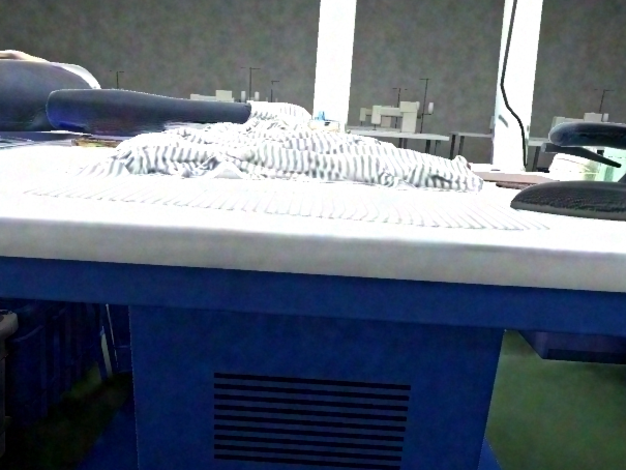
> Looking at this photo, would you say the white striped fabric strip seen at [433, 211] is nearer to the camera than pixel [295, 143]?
Yes.
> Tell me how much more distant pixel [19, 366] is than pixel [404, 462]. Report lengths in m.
0.218
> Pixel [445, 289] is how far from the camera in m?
0.455
